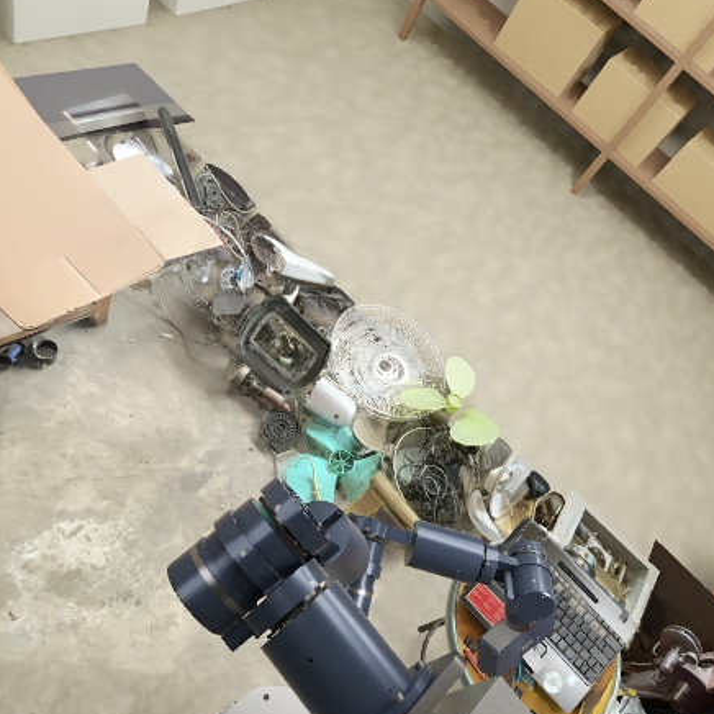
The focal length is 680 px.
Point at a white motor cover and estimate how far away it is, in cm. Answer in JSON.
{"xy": [333, 405], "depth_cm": 204.1}
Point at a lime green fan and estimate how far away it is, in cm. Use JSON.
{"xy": [449, 447], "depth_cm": 216.4}
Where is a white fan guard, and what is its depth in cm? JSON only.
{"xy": [361, 357], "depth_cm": 227.8}
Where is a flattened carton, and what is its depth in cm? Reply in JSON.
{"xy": [46, 236], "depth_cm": 155.5}
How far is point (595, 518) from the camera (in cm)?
212.1
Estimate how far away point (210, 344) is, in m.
2.060
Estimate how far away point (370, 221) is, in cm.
271.3
